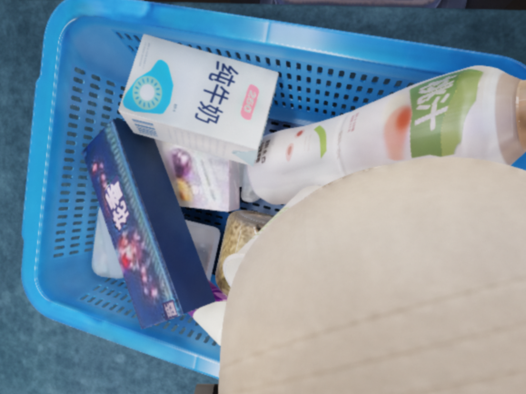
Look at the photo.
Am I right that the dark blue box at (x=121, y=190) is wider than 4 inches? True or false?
false
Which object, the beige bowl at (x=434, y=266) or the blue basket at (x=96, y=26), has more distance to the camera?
The blue basket lies farther out.
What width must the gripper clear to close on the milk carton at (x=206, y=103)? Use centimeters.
It's about 7.3 centimeters across.
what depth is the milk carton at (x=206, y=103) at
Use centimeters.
Its depth is about 25.0 centimeters.
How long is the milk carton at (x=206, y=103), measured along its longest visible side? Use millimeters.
It measures roughly 106 millimeters.
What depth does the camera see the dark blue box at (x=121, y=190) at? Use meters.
0.279 meters, roughly.
